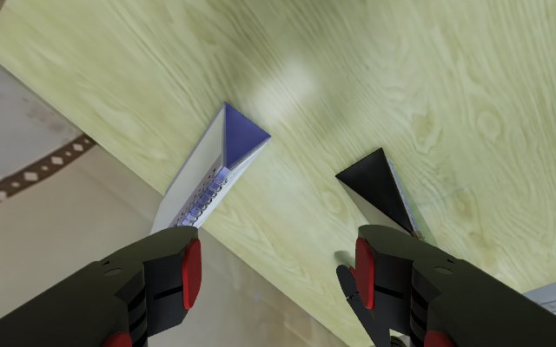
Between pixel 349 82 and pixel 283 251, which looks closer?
pixel 349 82

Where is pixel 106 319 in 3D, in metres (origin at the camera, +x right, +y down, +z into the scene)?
(-0.050, 0.043, 0.063)

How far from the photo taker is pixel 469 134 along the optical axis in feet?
1.093

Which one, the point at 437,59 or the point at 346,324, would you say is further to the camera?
the point at 346,324

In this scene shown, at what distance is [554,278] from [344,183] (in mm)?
597

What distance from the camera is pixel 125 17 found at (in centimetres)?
26.2

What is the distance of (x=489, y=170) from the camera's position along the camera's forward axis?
36.2 cm

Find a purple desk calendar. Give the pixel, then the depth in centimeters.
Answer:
(215, 162), 19.3 centimeters

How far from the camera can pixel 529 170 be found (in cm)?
36.3

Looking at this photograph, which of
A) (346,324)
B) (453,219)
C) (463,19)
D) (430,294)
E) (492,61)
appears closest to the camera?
(430,294)

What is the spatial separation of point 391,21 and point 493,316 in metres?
0.314

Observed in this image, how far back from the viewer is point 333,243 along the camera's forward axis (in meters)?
0.440

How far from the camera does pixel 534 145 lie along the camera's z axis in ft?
1.121

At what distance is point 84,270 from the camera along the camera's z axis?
9.0 cm

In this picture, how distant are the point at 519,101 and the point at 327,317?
58.3 cm

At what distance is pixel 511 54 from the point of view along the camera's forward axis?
0.282 meters

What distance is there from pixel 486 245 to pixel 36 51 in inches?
32.12

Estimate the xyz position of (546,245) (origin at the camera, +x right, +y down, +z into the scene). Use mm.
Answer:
(554, 149, 446)
